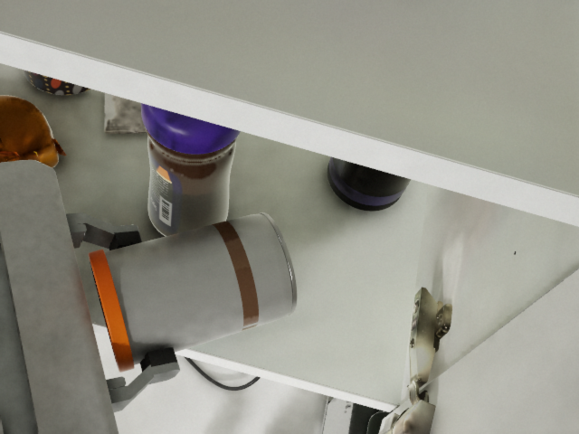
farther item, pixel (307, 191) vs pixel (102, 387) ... pixel (307, 191)
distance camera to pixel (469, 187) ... 257mm
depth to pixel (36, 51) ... 245mm
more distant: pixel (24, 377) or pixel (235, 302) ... pixel (235, 302)
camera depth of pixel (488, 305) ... 346mm
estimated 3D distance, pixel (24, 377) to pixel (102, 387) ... 40mm
